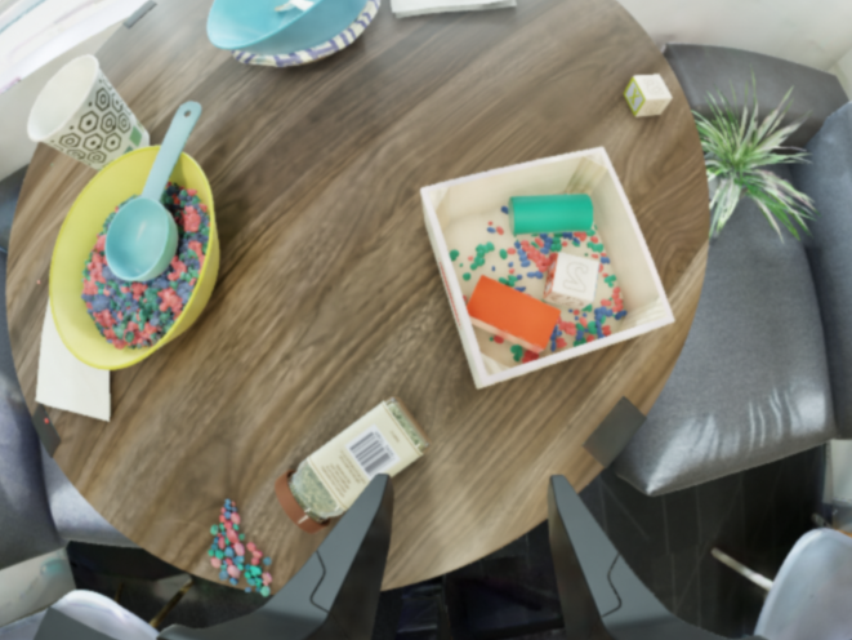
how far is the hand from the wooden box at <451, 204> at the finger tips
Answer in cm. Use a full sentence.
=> The wooden box at <451, 204> lies roughly 22.6cm from the fingertips.
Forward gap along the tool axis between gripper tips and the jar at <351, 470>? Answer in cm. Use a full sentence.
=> Looking down the gripper's axis, the fingertips are behind the jar at <351, 470> by 9.7cm.
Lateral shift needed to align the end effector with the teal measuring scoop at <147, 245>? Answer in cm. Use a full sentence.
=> Compared with the fingertips, the teal measuring scoop at <147, 245> sits off to the side by 26.1cm to the left.
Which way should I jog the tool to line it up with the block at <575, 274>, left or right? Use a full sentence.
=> Compared with the jaws, the block at <575, 274> is off to the right.
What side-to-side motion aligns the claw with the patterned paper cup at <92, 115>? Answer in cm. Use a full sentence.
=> Relative to the jaws, the side-to-side position of the patterned paper cup at <92, 115> is 31.8cm to the left.
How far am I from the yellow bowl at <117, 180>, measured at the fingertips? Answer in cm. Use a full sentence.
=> Right now, the yellow bowl at <117, 180> is 38.0cm from the gripper tips.
